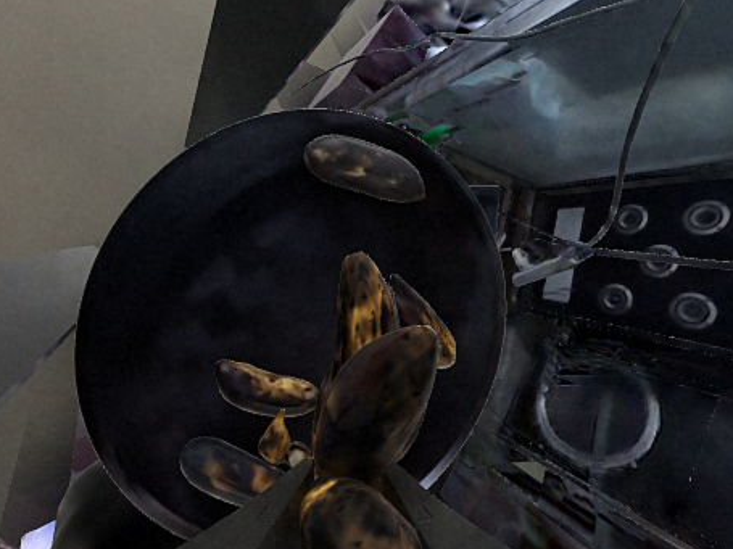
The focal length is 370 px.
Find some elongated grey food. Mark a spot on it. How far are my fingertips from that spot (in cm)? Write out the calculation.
Where the fingertips would meet: pixel (348, 466), depth: about 14.8 cm
Elongated grey food: pixel (347, 161), depth: about 23.5 cm
Ahead = object depth - fingertip depth = 23.5 - 14.8 = 8.7 cm
Right of the fingertips: about -0.2 cm
Down from the fingertips: about -14.1 cm
Straight-line distance = sqrt(ahead^2 + right^2 + down^2) = sqrt(8.7^2 + (-0.2)^2 + (-14.1)^2) = 16.6 cm
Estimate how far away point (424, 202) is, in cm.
29.2
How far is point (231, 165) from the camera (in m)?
0.229
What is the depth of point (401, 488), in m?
0.117
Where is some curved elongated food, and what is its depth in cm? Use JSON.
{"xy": [229, 377], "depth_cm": 22.3}
